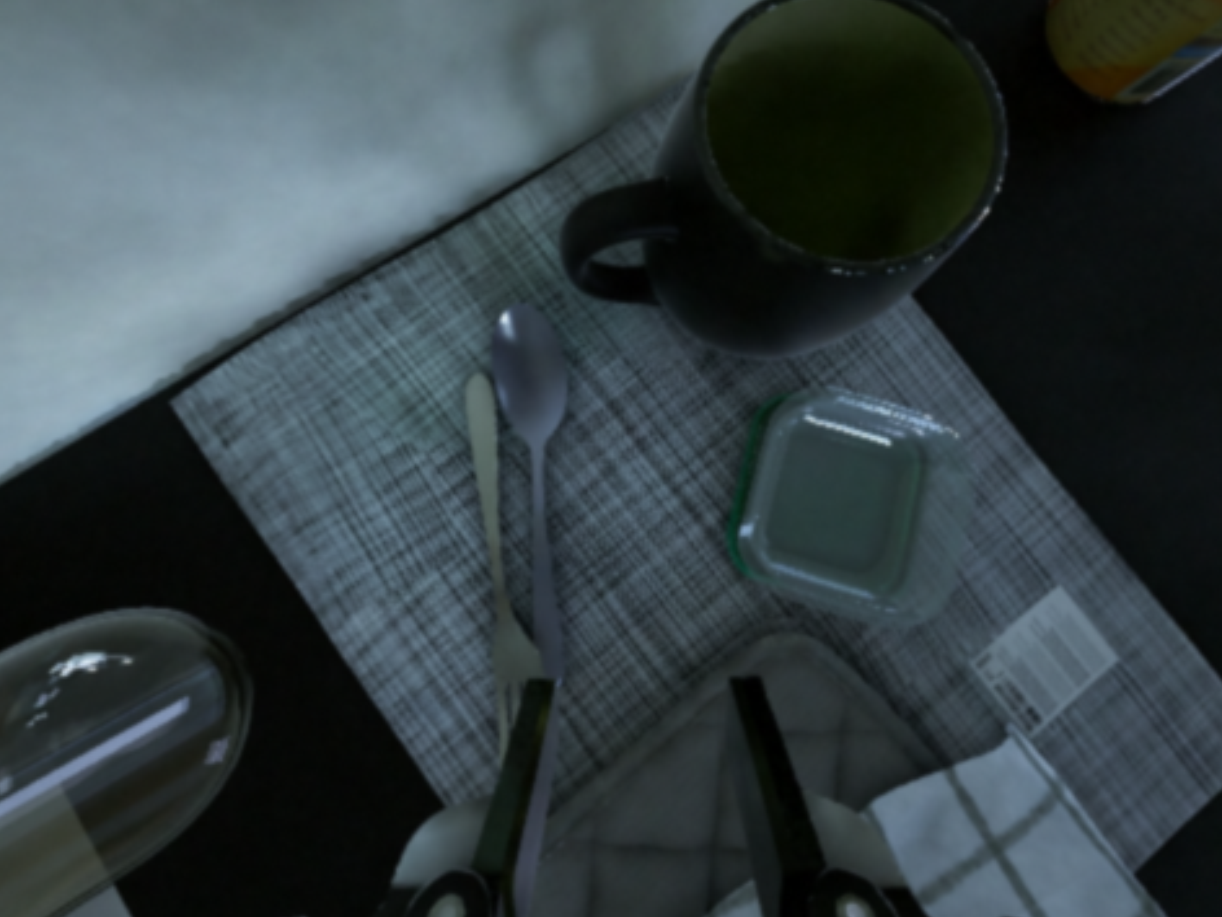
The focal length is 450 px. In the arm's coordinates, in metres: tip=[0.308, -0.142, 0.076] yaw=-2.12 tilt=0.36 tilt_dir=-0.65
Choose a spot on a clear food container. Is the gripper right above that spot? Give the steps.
Clear food container: pixel (855, 506)
Going straight down, the gripper lands at: (628, 576)
Offset right in the picture ≈ 0.109 m
Offset up in the picture ≈ 0.034 m
Picture right, in the arm's axes = (cos(yaw), sin(yaw)) = (cos(-2.12), sin(-2.12)) = (-0.522, -0.853)
Picture up, in the arm's axes = (-sin(yaw), cos(yaw)) = (0.853, -0.522)
Move = offset right × picture right + offset up × picture up = 0.109 × (-0.522, -0.853) + 0.034 × (0.853, -0.522) = (-0.028, -0.111) m
Target = tip + move = (0.308, -0.142) + (-0.028, -0.111) = (0.280, -0.253) m
Length of the move = √((-0.028)² + (-0.111)²) = 0.114 m
Lined up (within 0.02 m)? 0.114 ≥ 0.02, so no
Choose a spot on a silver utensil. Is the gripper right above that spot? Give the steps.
Silver utensil: pixel (524, 397)
Going straight down, the gripper lands at: (628, 576)
Offset right in the picture ≈ -0.051 m
Offset up in the picture ≈ 0.086 m
Picture right, in the arm's axes = (cos(yaw), sin(yaw)) = (cos(-2.12), sin(-2.12)) = (-0.522, -0.853)
Picture up, in the arm's axes = (-sin(yaw), cos(yaw)) = (0.853, -0.522)
Move = offset right × picture right + offset up × picture up = -0.051 × (-0.522, -0.853) + 0.086 × (0.853, -0.522) = (0.100, -0.001) m
Target = tip + move = (0.308, -0.142) + (0.100, -0.001) = (0.408, -0.143) m
Length of the move = √(0.100² + (-0.001)²) = 0.100 m
Lined up (within 0.02 m)? 0.100 ≥ 0.02, so no
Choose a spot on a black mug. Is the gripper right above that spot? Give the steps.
Black mug: pixel (765, 187)
Going straight down, the gripper lands at: (628, 576)
Offset right in the picture ≈ 0.066 m
Offset up in the picture ≈ 0.188 m
Picture right, in the arm's axes = (cos(yaw), sin(yaw)) = (cos(-2.12), sin(-2.12)) = (-0.522, -0.853)
Picture up, in the arm's axes = (-sin(yaw), cos(yaw)) = (0.853, -0.522)
Move = offset right × picture right + offset up × picture up = 0.066 × (-0.522, -0.853) + 0.188 × (0.853, -0.522) = (0.126, -0.154) m
Target = tip + move = (0.308, -0.142) + (0.126, -0.154) = (0.434, -0.296) m
Length of the move = √(0.126² + (-0.154)²) = 0.199 m
Lined up (within 0.02 m)? 0.199 ≥ 0.02, so no
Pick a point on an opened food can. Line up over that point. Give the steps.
Opened food can: pixel (1143, 34)
Going straight down, the gripper lands at: (628, 576)
Offset right in the picture ≈ 0.250 m
Offset up in the picture ≈ 0.263 m
Picture right, in the arm's axes = (cos(yaw), sin(yaw)) = (cos(-2.12), sin(-2.12)) = (-0.522, -0.853)
Picture up, in the arm's axes = (-sin(yaw), cos(yaw)) = (0.853, -0.522)
Move = offset right × picture right + offset up × picture up = 0.250 × (-0.522, -0.853) + 0.263 × (0.853, -0.522) = (0.094, -0.351) m
Target = tip + move = (0.308, -0.142) + (0.094, -0.351) = (0.402, -0.493) m
Length of the move = √(0.094² + (-0.351)²) = 0.363 m
Lined up already (within 0.02 m)? 0.363 ≥ 0.02, so no
